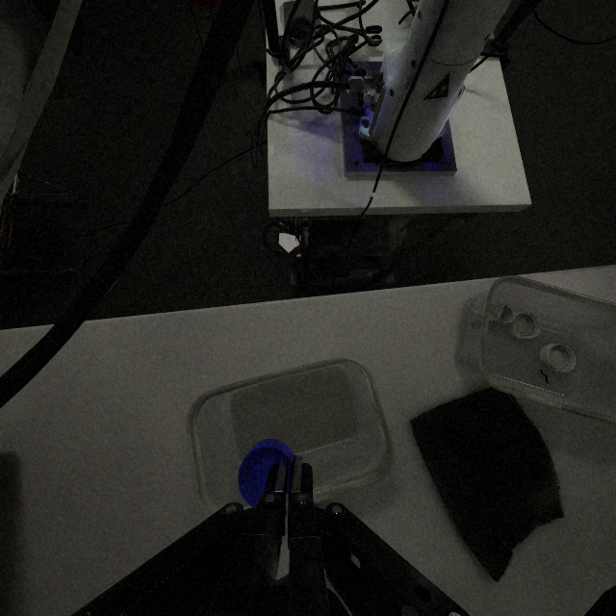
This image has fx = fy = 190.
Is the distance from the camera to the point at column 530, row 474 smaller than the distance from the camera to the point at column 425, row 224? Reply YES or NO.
YES.
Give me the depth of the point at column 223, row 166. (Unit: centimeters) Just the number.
128.6
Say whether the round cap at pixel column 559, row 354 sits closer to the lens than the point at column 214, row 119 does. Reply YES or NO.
YES.
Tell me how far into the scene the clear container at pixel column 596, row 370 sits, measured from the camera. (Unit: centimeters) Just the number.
21.6
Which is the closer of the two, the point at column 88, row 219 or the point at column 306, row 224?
point at column 306, row 224
